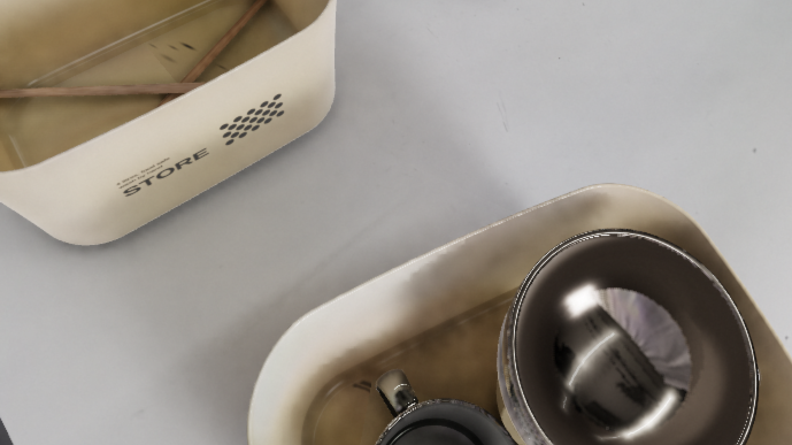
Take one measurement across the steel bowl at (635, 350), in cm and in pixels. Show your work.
True size ≈ 12.2 cm
Edge pixels: (502, 343), (752, 343)
Apparent size = 752 - 502 = 250 px
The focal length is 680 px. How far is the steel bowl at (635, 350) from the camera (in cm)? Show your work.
Distance from the camera = focal length * true size / apparent size = 680 * 12.2 / 250 = 33.2 cm
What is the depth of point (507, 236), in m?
0.370
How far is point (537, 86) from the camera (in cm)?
56.5
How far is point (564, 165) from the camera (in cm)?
53.3
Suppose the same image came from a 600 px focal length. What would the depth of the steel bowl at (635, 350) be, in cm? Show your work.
Distance from the camera = focal length * true size / apparent size = 600 * 12.2 / 250 = 29.3 cm
